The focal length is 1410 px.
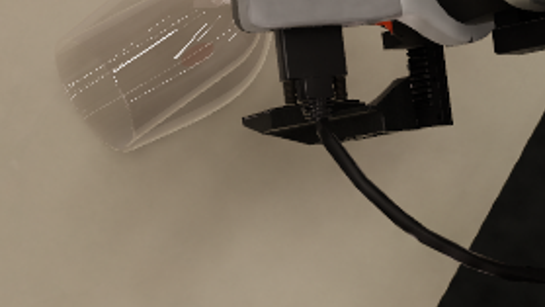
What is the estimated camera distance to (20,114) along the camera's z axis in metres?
0.633

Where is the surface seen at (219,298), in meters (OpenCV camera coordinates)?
(-0.022, 0.061, 0.600)

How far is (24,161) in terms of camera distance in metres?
0.621

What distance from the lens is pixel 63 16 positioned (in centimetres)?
66.4

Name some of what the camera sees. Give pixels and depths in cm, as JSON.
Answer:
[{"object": "clear wine glass", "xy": [180, 53], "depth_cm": 58.7}]

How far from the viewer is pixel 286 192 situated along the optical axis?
632 millimetres

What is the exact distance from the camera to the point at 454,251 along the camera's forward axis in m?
0.462

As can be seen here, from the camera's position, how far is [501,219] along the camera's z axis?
60.28 inches

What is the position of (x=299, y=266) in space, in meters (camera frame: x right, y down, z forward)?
(0.012, 0.049, 0.614)

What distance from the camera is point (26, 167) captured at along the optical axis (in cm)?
61.9

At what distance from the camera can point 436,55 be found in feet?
1.754
